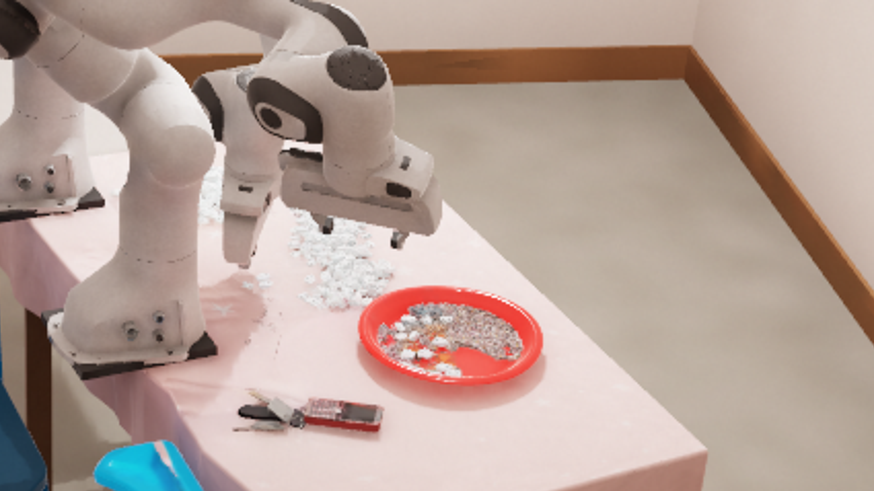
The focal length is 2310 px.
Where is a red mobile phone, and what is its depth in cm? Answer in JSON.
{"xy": [373, 418], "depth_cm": 316.4}
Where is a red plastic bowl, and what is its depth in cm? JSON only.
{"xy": [478, 374], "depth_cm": 330.3}
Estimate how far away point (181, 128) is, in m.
3.033
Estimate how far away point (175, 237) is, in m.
3.186
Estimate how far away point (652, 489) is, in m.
3.185
